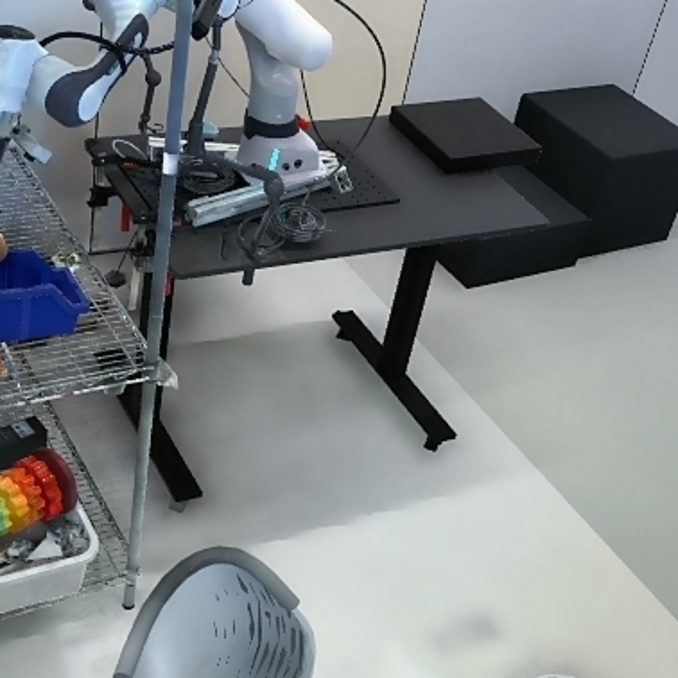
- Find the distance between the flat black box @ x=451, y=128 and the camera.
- Approximately 3.11 meters.
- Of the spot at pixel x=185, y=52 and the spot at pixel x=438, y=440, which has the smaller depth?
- The spot at pixel x=185, y=52.
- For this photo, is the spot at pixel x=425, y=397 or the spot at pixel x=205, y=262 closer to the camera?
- The spot at pixel x=205, y=262.
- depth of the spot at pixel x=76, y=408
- Approximately 3.16 meters.
